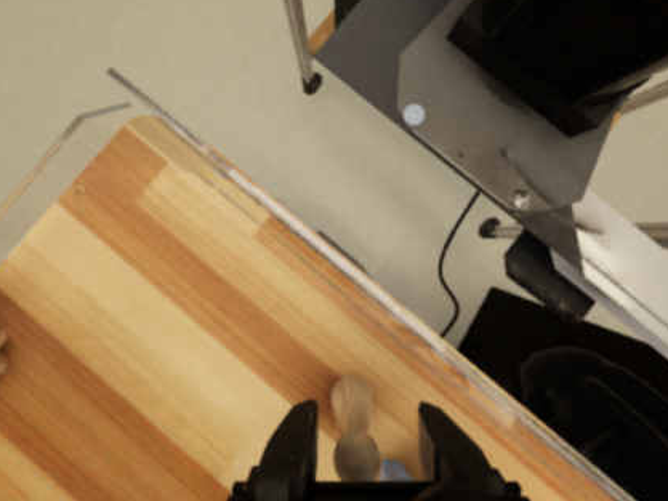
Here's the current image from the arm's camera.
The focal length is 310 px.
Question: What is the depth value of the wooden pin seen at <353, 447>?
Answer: Seen from the camera, the wooden pin seen at <353, 447> lies at a depth of 14.4 centimetres.

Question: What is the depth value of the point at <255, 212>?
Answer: Seen from the camera, the point at <255, 212> lies at a depth of 19.2 centimetres.

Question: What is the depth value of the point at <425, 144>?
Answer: Seen from the camera, the point at <425, 144> lies at a depth of 16.2 centimetres.

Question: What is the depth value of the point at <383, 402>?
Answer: Seen from the camera, the point at <383, 402> lies at a depth of 20.0 centimetres.

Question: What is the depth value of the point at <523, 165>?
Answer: Seen from the camera, the point at <523, 165> lies at a depth of 16.0 centimetres.

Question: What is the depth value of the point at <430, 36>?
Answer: Seen from the camera, the point at <430, 36> lies at a depth of 15.3 centimetres.

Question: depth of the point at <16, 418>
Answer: Relative to the camera, the point at <16, 418> sits at a depth of 20.5 centimetres.

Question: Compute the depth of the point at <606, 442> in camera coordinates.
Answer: Along the camera's viewing axis, the point at <606, 442> is 33.6 centimetres out.

